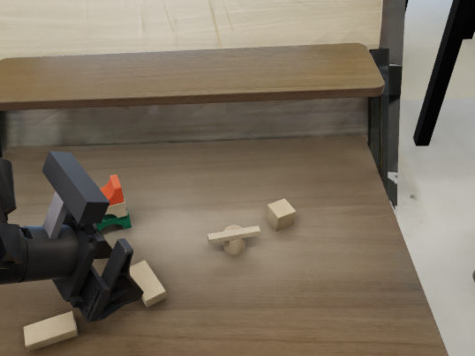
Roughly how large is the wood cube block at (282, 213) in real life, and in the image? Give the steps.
Physical size ~ 4.3 cm
Edges: (267, 219), (294, 209)
Size in pixels = sqrt((294 - 267)**2 + (219 - 209)**2) = 29 px
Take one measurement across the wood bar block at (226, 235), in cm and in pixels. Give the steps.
Physical size ~ 7.1 cm
Edges: (207, 239), (260, 230)
Size in pixels = sqrt((260 - 207)**2 + (239 - 230)**2) = 54 px
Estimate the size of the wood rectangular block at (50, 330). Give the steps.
Physical size ~ 6.1 cm
Edges: (24, 339), (75, 322)
Size in pixels = sqrt((75 - 24)**2 + (339 - 322)**2) = 54 px
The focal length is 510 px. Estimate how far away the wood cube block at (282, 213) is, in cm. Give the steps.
Depth = focal length * physical size / size in pixels = 510 * 4.3 / 29 = 75.6 cm
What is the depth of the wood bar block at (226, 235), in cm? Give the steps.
Depth = focal length * physical size / size in pixels = 510 * 7.1 / 54 = 67.1 cm
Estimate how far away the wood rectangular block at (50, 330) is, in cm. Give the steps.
Depth = focal length * physical size / size in pixels = 510 * 6.1 / 54 = 57.6 cm
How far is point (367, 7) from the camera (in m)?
0.855
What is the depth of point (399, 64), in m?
0.864
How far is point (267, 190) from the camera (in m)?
0.787
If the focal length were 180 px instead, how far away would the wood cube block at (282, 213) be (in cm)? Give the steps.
Depth = focal length * physical size / size in pixels = 180 * 4.3 / 29 = 26.7 cm
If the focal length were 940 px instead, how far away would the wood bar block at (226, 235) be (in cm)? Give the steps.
Depth = focal length * physical size / size in pixels = 940 * 7.1 / 54 = 123.6 cm
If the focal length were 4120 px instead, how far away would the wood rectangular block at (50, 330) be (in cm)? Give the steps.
Depth = focal length * physical size / size in pixels = 4120 * 6.1 / 54 = 465.4 cm
